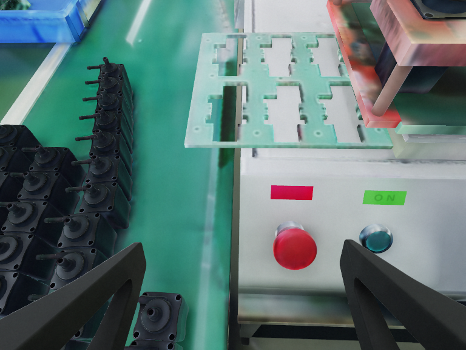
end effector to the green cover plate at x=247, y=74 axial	25 cm
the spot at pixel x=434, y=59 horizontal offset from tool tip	right by 12 cm
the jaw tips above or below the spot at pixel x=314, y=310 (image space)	above
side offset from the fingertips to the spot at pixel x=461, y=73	right by 19 cm
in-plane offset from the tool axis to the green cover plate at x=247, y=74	right by 0 cm / up by 4 cm
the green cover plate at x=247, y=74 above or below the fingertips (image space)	above
